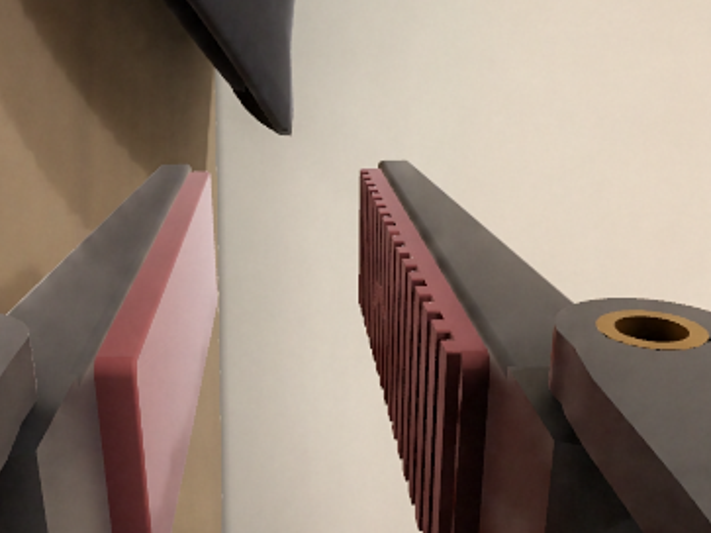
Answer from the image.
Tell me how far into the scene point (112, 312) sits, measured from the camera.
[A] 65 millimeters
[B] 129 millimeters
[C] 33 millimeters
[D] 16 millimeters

[A] 65 millimeters

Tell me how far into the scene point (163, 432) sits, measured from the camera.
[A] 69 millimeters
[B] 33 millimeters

[A] 69 millimeters

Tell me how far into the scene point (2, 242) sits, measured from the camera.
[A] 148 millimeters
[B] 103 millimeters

[A] 148 millimeters

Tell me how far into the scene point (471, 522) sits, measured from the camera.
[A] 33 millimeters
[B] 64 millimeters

[B] 64 millimeters

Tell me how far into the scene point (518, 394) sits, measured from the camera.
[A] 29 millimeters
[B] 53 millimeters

[B] 53 millimeters

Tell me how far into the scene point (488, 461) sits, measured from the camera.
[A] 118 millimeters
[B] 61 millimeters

[B] 61 millimeters

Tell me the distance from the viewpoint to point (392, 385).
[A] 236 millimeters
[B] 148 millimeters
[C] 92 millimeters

[C] 92 millimeters

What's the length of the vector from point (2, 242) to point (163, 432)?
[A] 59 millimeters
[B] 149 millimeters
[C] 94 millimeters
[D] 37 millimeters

[C] 94 millimeters

